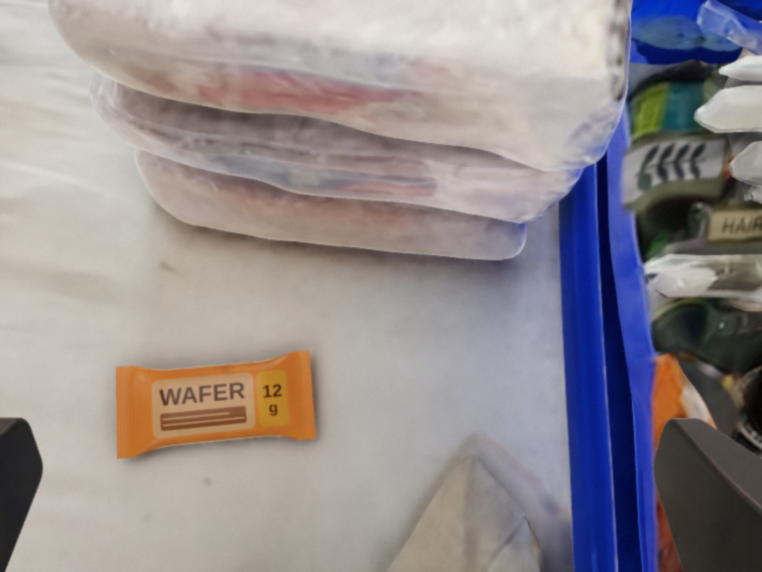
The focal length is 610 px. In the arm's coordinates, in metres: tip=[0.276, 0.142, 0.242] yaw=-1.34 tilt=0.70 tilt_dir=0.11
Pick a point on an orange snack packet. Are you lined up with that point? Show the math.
Orange snack packet: at (282, 383)
Spot straight below the gripper: (325, 420)
Offset right in the image ≈ -0.021 m
Offset up in the image ≈ 0.018 m
Image right, in the arm's axes = (cos(yaw), sin(yaw)) = (cos(-1.34), sin(-1.34)) = (0.229, -0.973)
Image up, in the arm's axes = (-sin(yaw), cos(yaw)) = (0.973, 0.229)
Move = offset right · image right + offset up · image up = -0.021 · (0.229, -0.973) + 0.018 · (0.973, 0.229) = (0.013, 0.025) m
New position = tip + move = (0.276, 0.142) + (0.013, 0.025) = (0.289, 0.167) m
Length of the move = √(0.013² + 0.025²) = 0.028 m
Lined up (within 0.02 m)? 0.028 ≥ 0.02, so no
